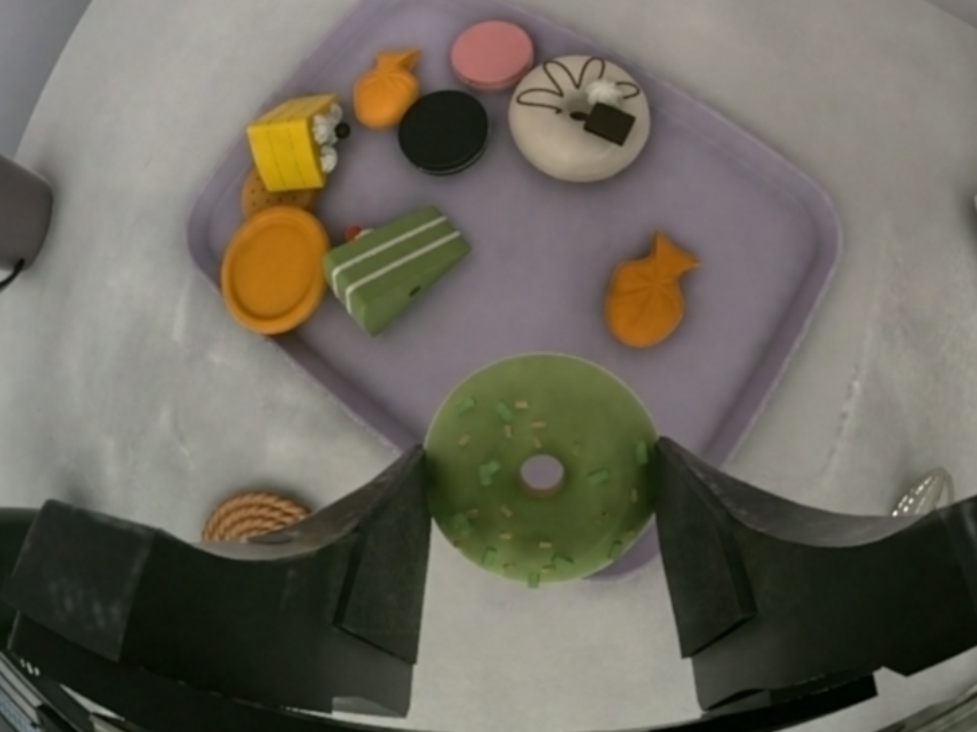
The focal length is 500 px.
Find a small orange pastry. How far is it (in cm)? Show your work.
Location: (654, 304)
Opposite edges: (616, 269), (681, 316)
Apparent span = sqrt((681 - 616)**2 + (316 - 269)**2) = 80 px
Physical span ~ 3.6 cm
Depth = focal length * physical span / apparent span = 500 * 3.6 / 80 = 22.5 cm
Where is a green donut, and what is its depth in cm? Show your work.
Location: (575, 393)
Opposite edges: (426, 470), (656, 470)
Apparent span = 656 - 426 = 230 px
Physical span ~ 6.2 cm
Depth = focal length * physical span / apparent span = 500 * 6.2 / 230 = 13.5 cm
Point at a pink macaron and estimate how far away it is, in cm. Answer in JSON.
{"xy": [482, 62], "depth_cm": 24.1}
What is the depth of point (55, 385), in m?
0.24
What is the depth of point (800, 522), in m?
0.06
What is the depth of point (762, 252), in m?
0.23
